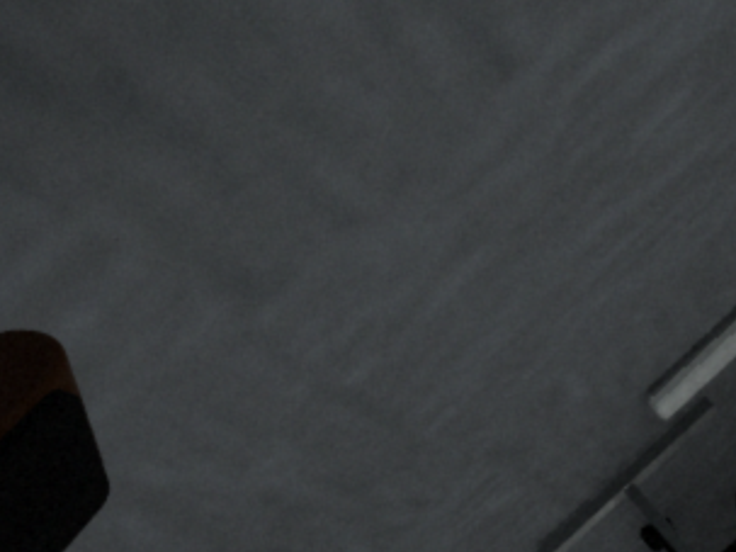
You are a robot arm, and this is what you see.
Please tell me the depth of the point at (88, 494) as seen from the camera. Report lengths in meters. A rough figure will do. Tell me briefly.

The point at (88, 494) lies at roughly 0.14 meters from the camera.

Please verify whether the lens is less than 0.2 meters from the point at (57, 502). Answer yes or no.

Yes

